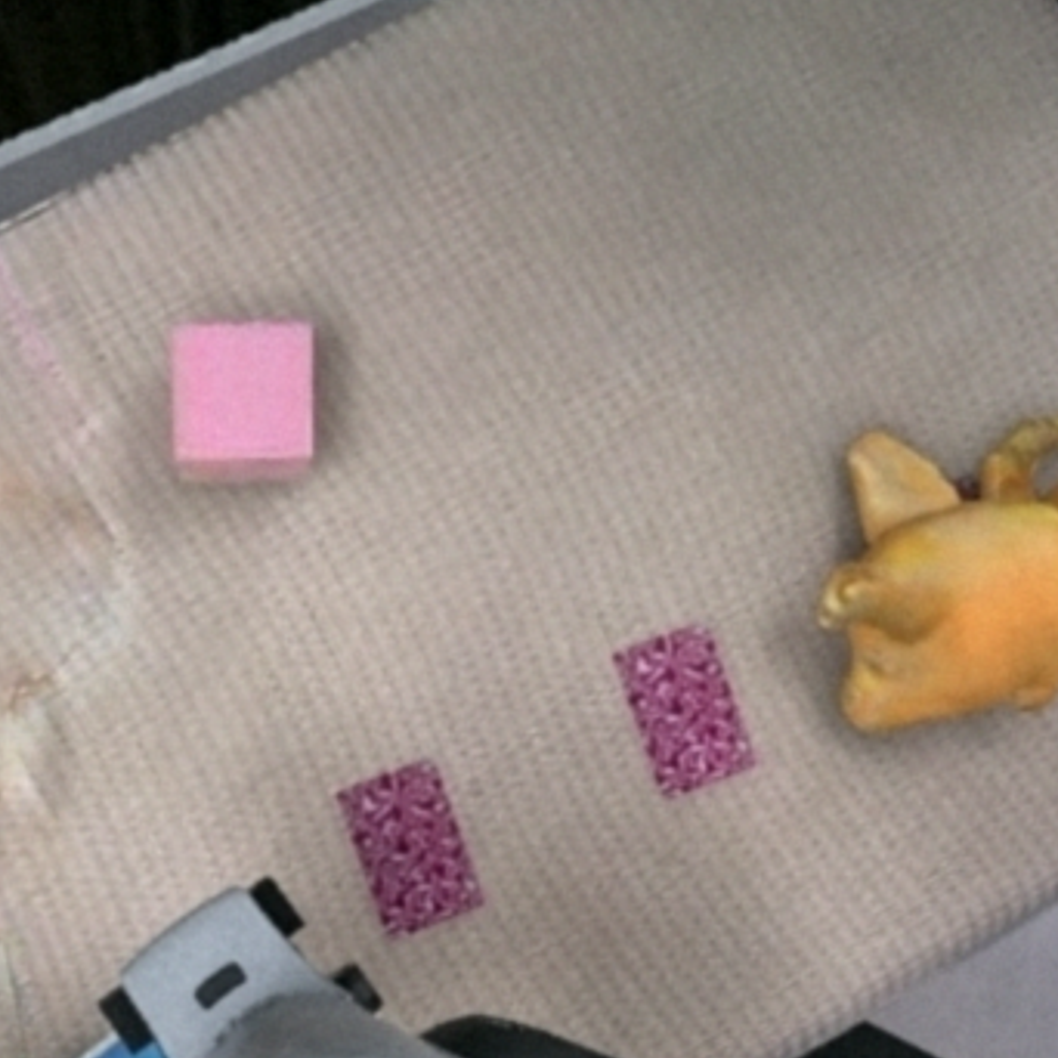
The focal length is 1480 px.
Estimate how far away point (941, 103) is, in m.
0.85
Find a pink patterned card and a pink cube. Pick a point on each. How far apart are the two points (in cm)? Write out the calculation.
Pink patterned card: at (688, 750), depth ≈ 83.1 cm
Pink cube: at (218, 422), depth ≈ 74.3 cm
Difference across the image ≈ 30.8 cm
Depth difference = 83.1 - 74.3 = 8.8 cm
Total distance = √(difference across the image² + depth difference²) = √(30.8² + 8.8²) = 32.0 cm
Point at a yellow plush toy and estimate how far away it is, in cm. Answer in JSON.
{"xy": [997, 595], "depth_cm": 74.8}
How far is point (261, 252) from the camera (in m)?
0.82
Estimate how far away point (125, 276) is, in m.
0.81
